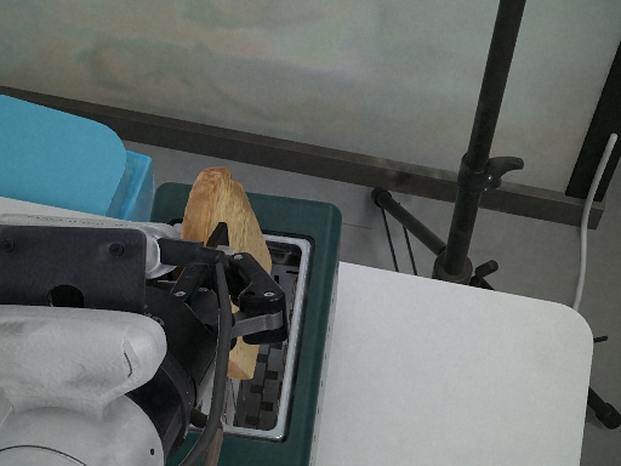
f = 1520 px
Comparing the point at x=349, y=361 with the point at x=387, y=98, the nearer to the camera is the point at x=349, y=361.
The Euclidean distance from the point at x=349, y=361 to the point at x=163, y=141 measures 29.4 in.
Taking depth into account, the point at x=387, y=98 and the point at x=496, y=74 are 20.4 in apart.
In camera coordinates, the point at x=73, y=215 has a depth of 47.0 in.
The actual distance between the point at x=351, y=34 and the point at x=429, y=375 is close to 21.7 in.
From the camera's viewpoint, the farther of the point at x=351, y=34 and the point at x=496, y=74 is the point at x=351, y=34.
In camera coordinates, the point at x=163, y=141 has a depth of 72.1 in.
